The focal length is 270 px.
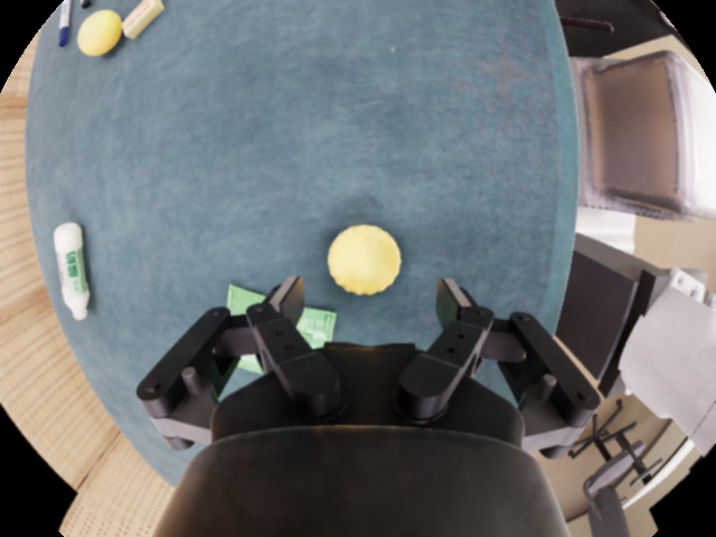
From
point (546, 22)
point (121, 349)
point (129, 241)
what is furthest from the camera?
point (121, 349)

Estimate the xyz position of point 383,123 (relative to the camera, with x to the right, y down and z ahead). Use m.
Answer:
(0.017, -0.097, 0.166)

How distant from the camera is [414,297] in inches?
8.15

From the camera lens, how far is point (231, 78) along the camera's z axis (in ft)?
0.511

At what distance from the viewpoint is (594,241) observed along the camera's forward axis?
375 millimetres

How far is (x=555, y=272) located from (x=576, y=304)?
0.188 metres

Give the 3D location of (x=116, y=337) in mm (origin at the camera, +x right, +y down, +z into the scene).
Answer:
(-305, 87, 245)

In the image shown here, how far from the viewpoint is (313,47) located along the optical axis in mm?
148

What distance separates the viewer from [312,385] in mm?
59

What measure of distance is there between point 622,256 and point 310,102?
46.7cm

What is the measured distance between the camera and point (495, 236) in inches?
7.42

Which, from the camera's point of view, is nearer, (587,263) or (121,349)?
(121,349)

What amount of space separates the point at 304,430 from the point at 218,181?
0.662 feet

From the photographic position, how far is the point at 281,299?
0.396 ft

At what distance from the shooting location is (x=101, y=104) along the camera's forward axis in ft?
0.505

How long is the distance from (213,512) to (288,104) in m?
0.204

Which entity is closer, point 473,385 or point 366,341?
point 473,385
